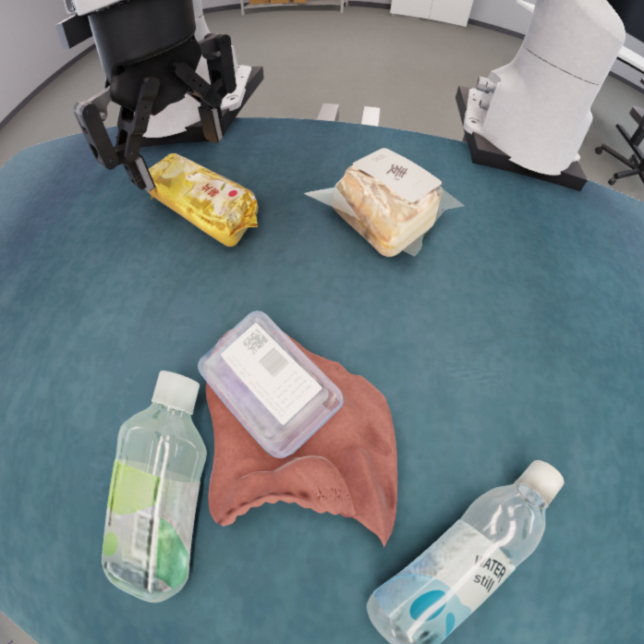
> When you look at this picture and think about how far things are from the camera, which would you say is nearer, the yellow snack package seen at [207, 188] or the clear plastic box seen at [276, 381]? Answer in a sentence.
In the depth comparison of the yellow snack package seen at [207, 188] and the clear plastic box seen at [276, 381], the closer one is the clear plastic box.
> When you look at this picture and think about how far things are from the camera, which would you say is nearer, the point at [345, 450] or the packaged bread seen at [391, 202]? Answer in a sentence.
In the depth comparison of the point at [345, 450] and the packaged bread seen at [391, 202], the closer one is the point at [345, 450].
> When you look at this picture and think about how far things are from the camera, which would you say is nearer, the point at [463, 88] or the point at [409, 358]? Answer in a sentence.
In the depth comparison of the point at [463, 88] and the point at [409, 358], the closer one is the point at [409, 358].
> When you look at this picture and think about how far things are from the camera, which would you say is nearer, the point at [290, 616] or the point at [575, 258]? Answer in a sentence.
In the depth comparison of the point at [290, 616] and the point at [575, 258], the closer one is the point at [290, 616].
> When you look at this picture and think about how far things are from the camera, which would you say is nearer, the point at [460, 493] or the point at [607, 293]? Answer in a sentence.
In the depth comparison of the point at [460, 493] and the point at [607, 293], the closer one is the point at [460, 493].
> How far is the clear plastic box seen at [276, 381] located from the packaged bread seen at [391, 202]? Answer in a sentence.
The distance from the clear plastic box seen at [276, 381] to the packaged bread seen at [391, 202] is 16.9 centimetres.
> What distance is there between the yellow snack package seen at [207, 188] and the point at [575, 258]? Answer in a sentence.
The 3D distance between the yellow snack package seen at [207, 188] and the point at [575, 258] comes to 40.3 centimetres.
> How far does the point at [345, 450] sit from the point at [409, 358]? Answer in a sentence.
Between the point at [409, 358] and the point at [345, 450], the distance is 8.9 centimetres.
